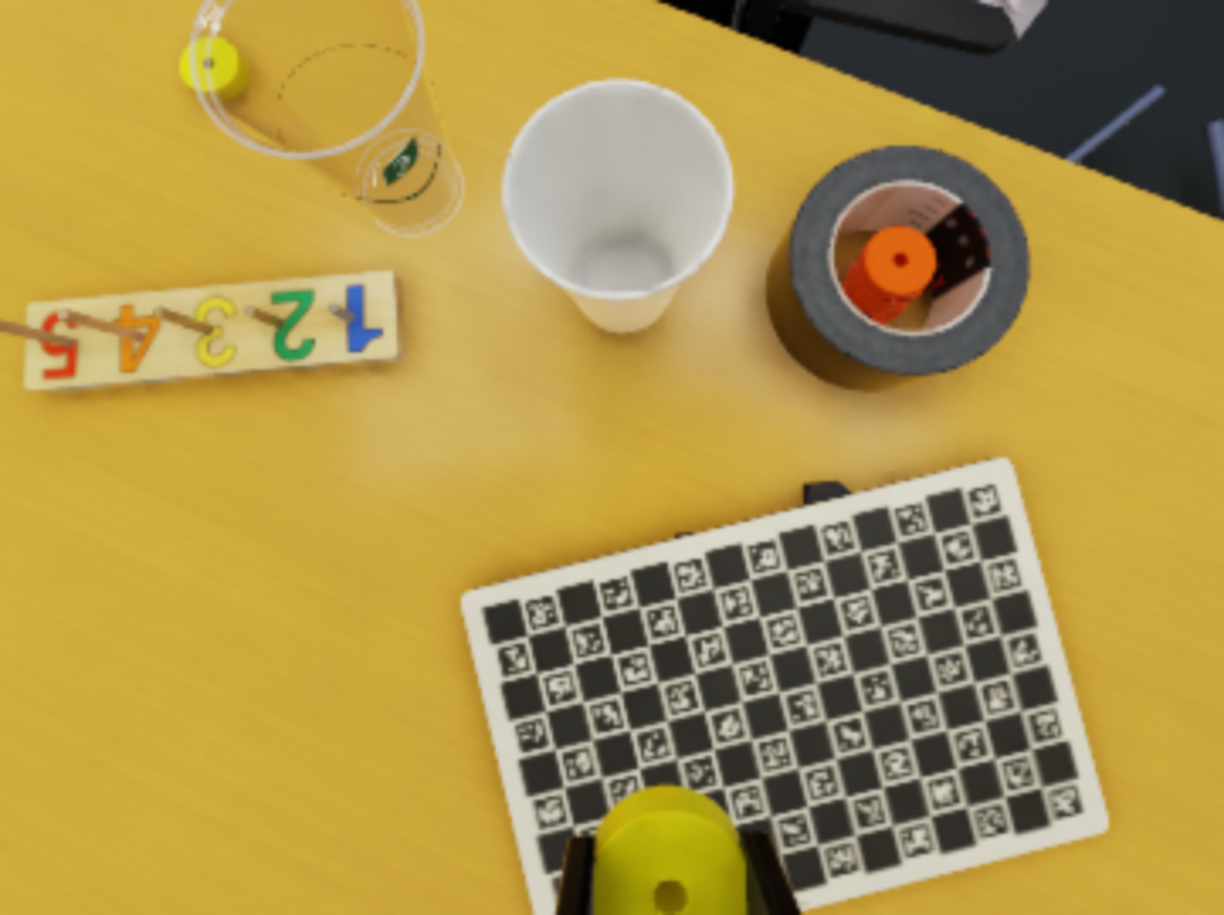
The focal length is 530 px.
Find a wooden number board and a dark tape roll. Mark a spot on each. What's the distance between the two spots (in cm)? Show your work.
Wooden number board: at (137, 323), depth ≈ 30.0 cm
Dark tape roll: at (964, 259), depth ≈ 27.4 cm
Difference across the image ≈ 45.5 cm
Depth difference = 30.0 - 27.4 = 2.6 cm
Distance = √(difference across the image² + depth difference²) = √(45.5² + 2.6²) = 45.6 cm
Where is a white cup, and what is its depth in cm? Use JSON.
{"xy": [615, 160], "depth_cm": 24.5}
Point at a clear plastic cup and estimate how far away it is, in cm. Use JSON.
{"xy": [310, 28], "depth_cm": 24.5}
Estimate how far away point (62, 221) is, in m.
0.319
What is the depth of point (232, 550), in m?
0.298
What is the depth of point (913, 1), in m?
0.408
